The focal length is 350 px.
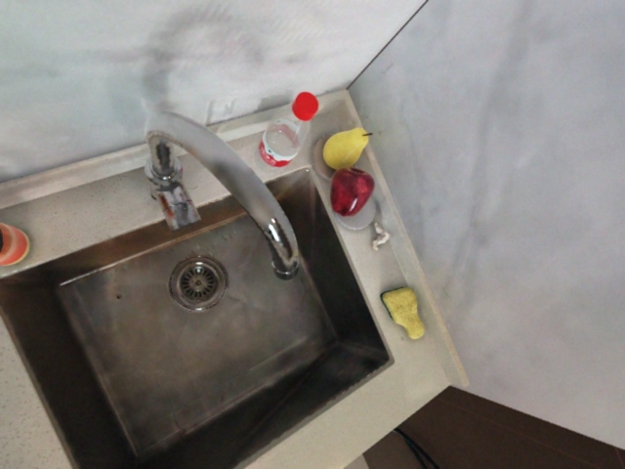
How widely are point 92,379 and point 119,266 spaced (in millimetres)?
209

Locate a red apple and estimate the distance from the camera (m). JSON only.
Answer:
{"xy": [350, 195], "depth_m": 0.577}

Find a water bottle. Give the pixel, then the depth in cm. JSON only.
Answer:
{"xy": [287, 142], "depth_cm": 47.8}

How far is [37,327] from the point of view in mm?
528

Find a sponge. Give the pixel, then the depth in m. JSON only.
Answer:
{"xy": [407, 315], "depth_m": 0.660}

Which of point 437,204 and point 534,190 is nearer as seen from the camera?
point 534,190

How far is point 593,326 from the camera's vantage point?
41.8 cm

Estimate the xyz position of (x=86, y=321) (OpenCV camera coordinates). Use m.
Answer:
(-0.428, 0.166, 0.664)

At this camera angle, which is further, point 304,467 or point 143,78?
point 304,467

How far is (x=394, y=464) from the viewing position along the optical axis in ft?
3.937

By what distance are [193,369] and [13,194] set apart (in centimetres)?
45.5

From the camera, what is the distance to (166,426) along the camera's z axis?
693mm

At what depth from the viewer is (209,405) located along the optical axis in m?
0.727

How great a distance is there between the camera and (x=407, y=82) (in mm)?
518

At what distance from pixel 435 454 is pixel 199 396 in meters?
0.624

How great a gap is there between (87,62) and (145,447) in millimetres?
686

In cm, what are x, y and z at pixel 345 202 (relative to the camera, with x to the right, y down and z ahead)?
(5.5, -5.3, 58.6)

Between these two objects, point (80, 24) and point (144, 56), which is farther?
point (144, 56)

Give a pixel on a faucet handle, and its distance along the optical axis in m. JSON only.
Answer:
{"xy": [185, 216], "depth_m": 0.455}

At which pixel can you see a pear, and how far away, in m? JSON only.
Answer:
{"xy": [336, 153], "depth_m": 0.610}

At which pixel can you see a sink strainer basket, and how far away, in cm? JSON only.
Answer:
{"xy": [203, 285], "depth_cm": 77.7}

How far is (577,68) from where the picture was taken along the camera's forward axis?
0.336 m

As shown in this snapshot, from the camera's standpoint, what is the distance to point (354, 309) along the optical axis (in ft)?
2.368
